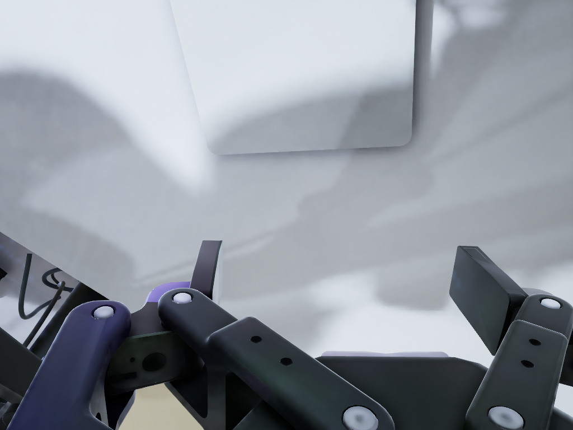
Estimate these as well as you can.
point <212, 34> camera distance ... 217 mm.
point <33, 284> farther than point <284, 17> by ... 414 mm.
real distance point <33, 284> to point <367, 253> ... 534 mm.
